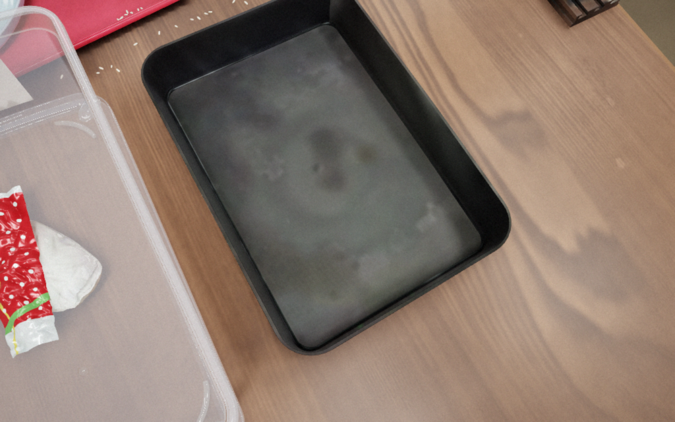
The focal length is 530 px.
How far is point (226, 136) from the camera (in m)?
0.448
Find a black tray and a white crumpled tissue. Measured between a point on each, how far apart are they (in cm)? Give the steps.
Black tray: at (327, 257), depth ≈ 41.3 cm
White crumpled tissue: at (74, 280), depth ≈ 37.5 cm
Offset in the image plane ≈ 17.9 cm
Depth offset = 41.3 - 37.5 = 3.8 cm
Distance = sqrt(offset in the image plane^2 + depth offset^2) = sqrt(17.9^2 + 3.8^2) = 18.3 cm
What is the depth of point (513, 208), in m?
0.439
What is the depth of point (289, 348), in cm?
34.6
